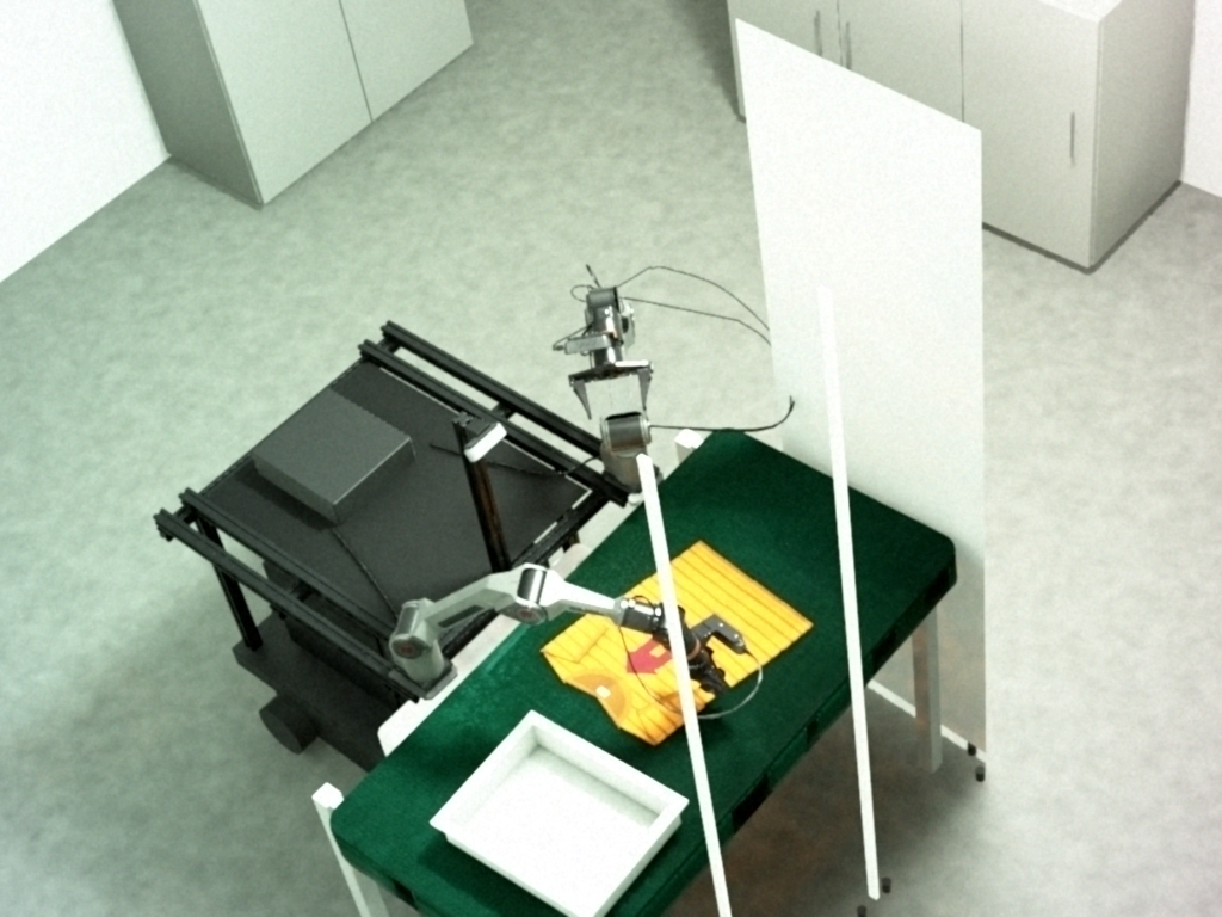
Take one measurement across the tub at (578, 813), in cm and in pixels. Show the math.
Actual size ≈ 36.3 cm
Edges: (480, 766), (643, 867)
Apparent size = √((643 − 480)² + (867 − 766)²) = 192 px
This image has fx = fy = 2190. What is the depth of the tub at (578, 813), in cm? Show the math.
Distance = focal length × actual size ÷ apparent size = 2190 × 36.3 ÷ 192 = 414.0 cm
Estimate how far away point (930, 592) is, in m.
4.30
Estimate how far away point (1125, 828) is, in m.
4.71
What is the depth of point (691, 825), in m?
3.98
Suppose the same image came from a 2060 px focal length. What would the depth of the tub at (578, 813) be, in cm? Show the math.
Distance = focal length × actual size ÷ apparent size = 2060 × 36.3 ÷ 192 = 389.5 cm
